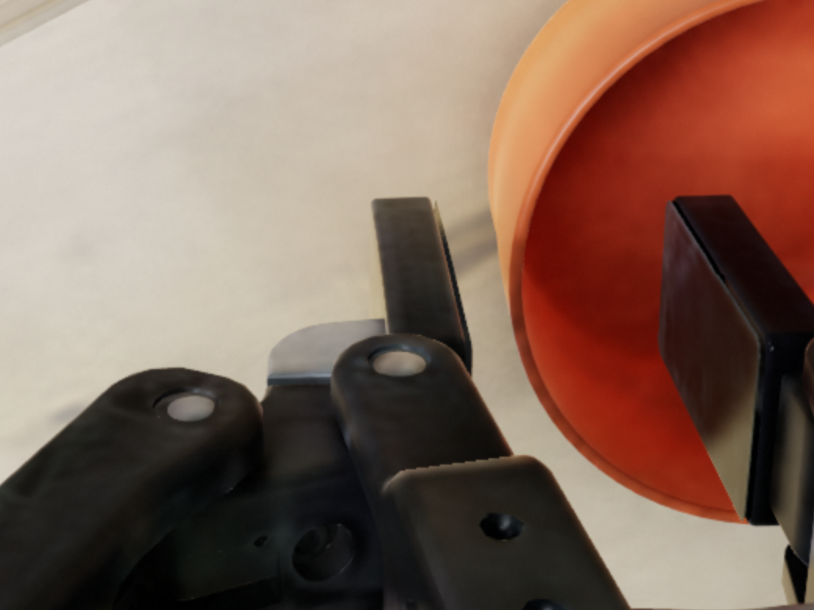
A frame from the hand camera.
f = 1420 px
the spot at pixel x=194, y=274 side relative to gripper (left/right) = left
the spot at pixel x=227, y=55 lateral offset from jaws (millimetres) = left 41
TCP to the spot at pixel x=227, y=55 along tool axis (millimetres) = 52
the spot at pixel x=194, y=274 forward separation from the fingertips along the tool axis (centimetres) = 5.1
